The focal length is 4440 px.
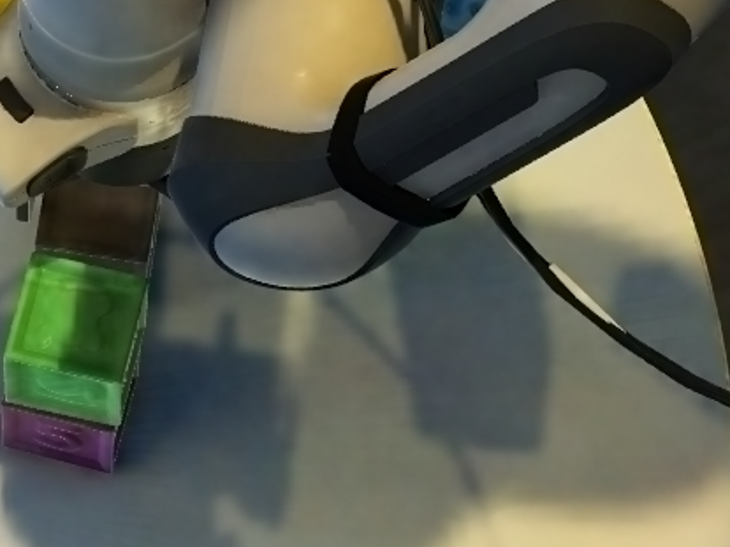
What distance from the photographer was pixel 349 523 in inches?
82.15

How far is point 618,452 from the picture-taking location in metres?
2.110

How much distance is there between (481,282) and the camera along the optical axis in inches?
84.23

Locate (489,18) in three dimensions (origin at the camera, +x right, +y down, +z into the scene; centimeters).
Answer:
(4.7, -9.7, 169.1)

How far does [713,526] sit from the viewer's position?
2.098m

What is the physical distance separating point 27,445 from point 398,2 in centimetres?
38.0

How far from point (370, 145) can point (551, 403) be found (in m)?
0.411

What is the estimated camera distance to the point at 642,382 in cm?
212.5

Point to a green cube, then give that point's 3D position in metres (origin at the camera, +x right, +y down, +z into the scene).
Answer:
[99,343], at (-0.120, 0.032, 1.999)

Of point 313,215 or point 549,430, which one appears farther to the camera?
point 549,430

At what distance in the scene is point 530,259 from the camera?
5.931 ft

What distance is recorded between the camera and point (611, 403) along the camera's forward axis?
2.119 m

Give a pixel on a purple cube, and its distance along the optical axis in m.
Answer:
(88, 452), 2.075 m

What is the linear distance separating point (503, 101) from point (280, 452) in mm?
439

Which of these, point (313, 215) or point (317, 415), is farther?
point (317, 415)

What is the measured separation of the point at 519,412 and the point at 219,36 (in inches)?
14.71

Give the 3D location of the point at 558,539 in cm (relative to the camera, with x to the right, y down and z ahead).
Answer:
(9.1, 12.5, 209.1)

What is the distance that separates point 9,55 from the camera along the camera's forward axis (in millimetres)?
1900

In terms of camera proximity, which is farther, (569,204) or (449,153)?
(569,204)
